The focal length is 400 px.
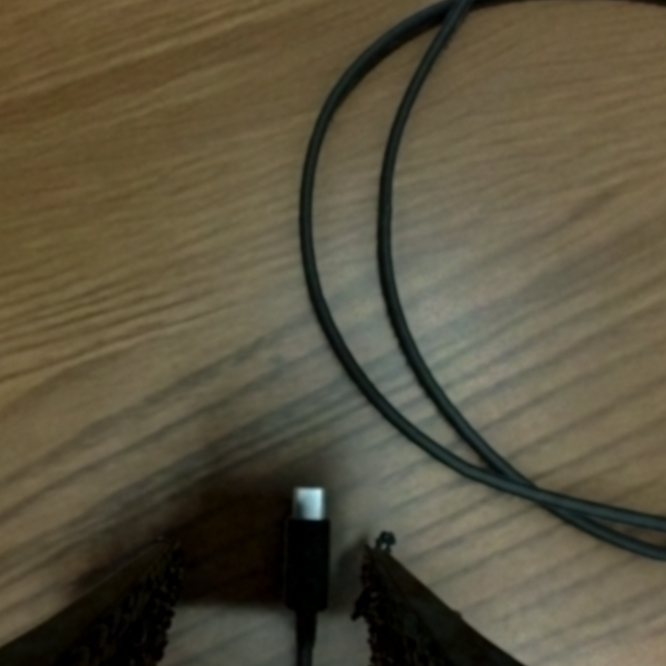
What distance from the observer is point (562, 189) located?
139 mm

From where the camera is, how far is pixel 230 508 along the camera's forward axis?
0.098m

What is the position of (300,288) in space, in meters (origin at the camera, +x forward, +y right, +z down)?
(0.120, -0.011, -0.011)

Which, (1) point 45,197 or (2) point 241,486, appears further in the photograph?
(1) point 45,197

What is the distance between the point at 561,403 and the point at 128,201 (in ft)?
0.460

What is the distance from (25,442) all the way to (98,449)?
0.021 metres

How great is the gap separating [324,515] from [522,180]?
0.117 meters

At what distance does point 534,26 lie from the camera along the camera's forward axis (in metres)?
0.157

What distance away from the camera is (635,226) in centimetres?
13.8

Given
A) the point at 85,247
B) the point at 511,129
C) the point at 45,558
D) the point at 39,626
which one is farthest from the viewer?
the point at 511,129

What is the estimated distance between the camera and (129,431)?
0.102 metres

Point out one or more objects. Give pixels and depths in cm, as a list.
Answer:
- small black usb plug [306, 542]: 9.1 cm

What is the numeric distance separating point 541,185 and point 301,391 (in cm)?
9.6

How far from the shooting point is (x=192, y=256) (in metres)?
0.120

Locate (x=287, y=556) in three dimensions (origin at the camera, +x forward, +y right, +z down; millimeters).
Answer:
(91, -12, 57)

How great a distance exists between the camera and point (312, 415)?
10.9 centimetres

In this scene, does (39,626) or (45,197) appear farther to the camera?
(45,197)

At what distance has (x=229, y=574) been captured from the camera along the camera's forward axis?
0.093 m
